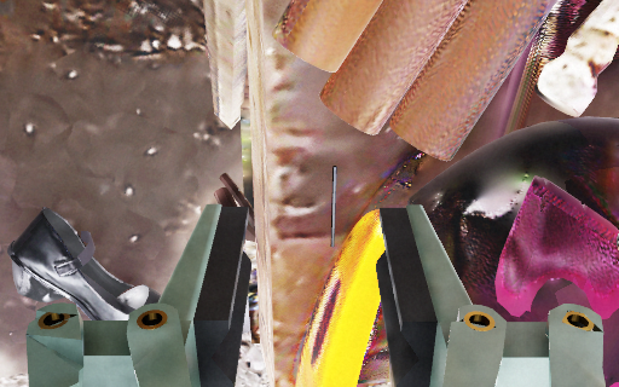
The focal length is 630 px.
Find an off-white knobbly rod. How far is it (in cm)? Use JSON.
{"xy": [572, 84], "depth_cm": 22.0}
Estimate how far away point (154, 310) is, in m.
0.13
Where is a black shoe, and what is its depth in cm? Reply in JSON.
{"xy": [52, 266], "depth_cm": 63.4}
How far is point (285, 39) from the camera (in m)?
0.19
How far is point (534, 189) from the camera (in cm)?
19.5
